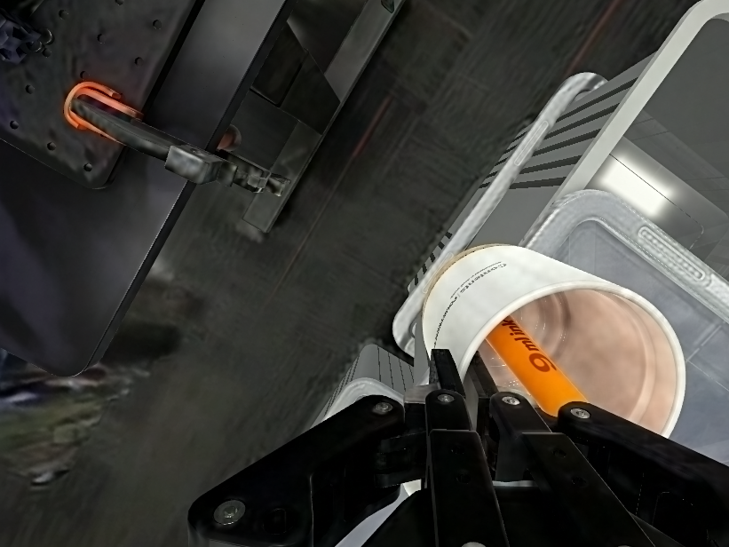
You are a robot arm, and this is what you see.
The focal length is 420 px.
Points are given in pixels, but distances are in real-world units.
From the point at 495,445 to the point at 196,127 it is twenty-seven centimetres.
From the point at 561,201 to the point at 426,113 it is sixty-six centimetres.
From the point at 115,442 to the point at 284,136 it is ninety-three centimetres.
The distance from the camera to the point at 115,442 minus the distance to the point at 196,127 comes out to ninety-two centimetres.
